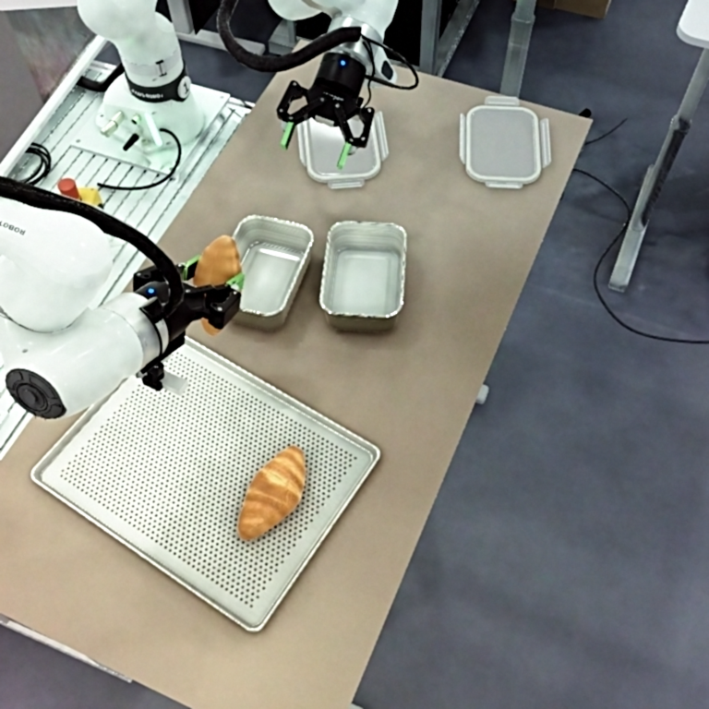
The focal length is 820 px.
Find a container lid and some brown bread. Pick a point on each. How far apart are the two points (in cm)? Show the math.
Container lid: pixel (514, 157), depth ≈ 148.7 cm
Brown bread: pixel (271, 498), depth ≈ 111.1 cm
Gap across the image ≈ 68.4 cm
Depth gap = 148.7 − 111.1 = 37.6 cm
Total distance = √(gap across the image² + depth gap²) = √(68.4² + 37.6²) = 78.1 cm
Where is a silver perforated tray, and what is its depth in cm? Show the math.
Pixel: (285, 575)
Opposite edges: (142, 556), (263, 381)
Apparent span = √((263 − 142)² + (556 − 381)²) = 213 px
True span ≈ 30.8 cm
Depth = focal length × true span ÷ apparent span = 820 × 30.8 ÷ 213 = 118.6 cm
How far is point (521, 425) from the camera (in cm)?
219.8
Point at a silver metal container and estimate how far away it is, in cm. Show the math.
Pixel: (374, 296)
Opposite edges: (323, 273), (404, 279)
Apparent span = √((404 − 323)² + (279 − 273)²) = 81 px
True span ≈ 12.8 cm
Depth = focal length × true span ÷ apparent span = 820 × 12.8 ÷ 81 = 129.6 cm
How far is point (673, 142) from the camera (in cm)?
218.5
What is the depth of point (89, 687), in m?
1.866
